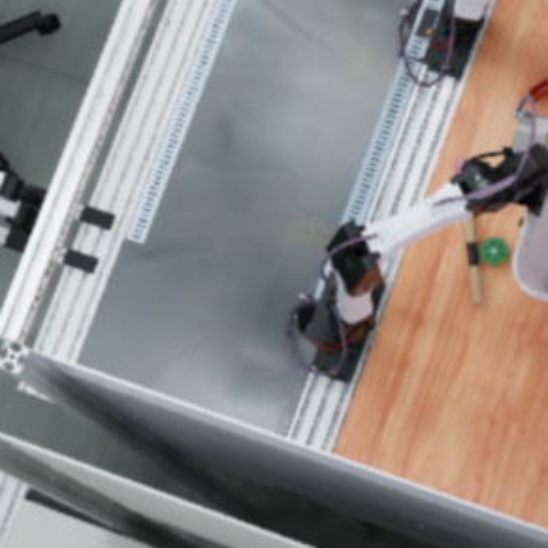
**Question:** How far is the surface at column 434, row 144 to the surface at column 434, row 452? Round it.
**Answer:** 0.6 metres

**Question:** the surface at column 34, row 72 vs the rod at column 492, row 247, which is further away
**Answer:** The surface at column 34, row 72

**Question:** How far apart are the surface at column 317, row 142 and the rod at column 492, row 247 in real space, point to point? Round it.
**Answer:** 0.4 metres

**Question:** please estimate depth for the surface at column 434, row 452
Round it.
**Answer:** 4.3 metres

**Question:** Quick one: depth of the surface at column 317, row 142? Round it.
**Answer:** 4.4 metres

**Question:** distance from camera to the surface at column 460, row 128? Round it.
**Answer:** 4.4 metres

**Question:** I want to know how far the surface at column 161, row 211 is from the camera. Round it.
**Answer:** 4.4 metres

